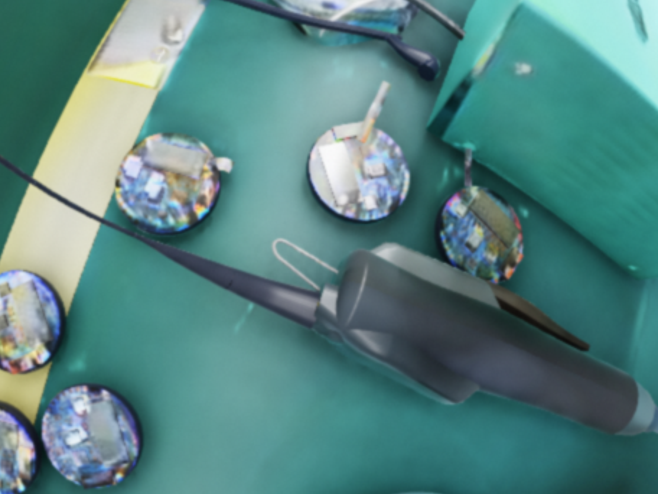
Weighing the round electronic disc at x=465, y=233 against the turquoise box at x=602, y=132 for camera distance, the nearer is the turquoise box.
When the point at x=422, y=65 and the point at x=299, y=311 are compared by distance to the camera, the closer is the point at x=299, y=311.
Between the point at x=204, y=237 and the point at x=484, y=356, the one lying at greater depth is the point at x=204, y=237.
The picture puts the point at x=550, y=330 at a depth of 17.7 cm.
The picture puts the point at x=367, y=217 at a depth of 18.5 cm.
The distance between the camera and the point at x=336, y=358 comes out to 18.1 cm.
